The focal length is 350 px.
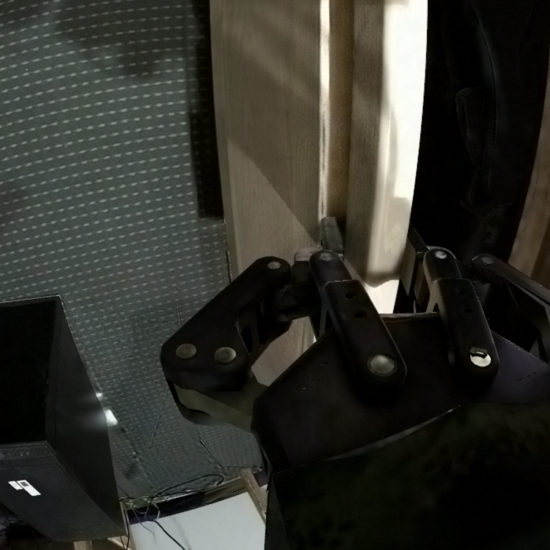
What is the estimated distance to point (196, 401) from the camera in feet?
0.290

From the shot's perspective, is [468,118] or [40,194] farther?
[40,194]

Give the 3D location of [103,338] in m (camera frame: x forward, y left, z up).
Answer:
(0.943, 0.507, -0.196)

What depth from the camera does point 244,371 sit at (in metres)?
0.084

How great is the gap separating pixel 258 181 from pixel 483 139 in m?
0.183

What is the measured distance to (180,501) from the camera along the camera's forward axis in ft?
5.160

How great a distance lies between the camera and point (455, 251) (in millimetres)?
326

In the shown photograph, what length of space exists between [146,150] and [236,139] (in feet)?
1.905

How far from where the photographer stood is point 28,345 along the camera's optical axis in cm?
65.4

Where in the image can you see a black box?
[19, 369]

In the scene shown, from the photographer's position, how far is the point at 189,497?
1597mm

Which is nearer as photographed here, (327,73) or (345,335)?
(345,335)

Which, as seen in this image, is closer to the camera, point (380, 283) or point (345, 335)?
point (345, 335)

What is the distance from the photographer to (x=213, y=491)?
1.637 m

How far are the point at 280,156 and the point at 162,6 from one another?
687 millimetres

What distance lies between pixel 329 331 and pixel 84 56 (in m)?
0.795

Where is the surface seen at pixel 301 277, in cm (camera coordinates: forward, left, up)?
(12.4, -1.0, -0.1)

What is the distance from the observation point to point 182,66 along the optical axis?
668mm
